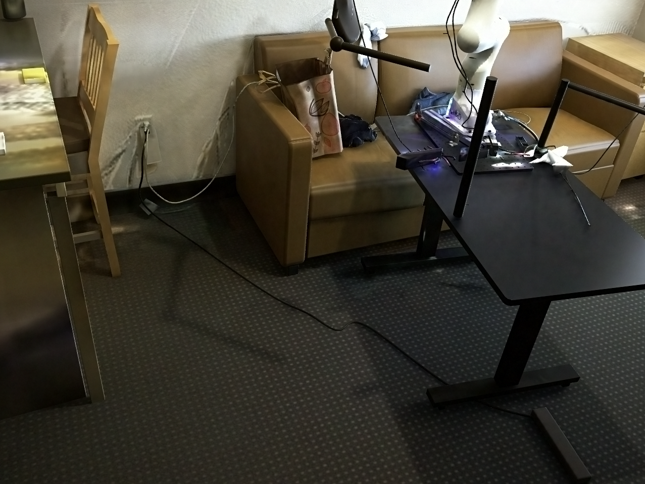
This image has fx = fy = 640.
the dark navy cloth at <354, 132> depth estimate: 2.9 m
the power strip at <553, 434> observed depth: 2.3 m
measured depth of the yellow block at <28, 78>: 2.0 m
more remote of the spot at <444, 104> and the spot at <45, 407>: the spot at <444, 104>
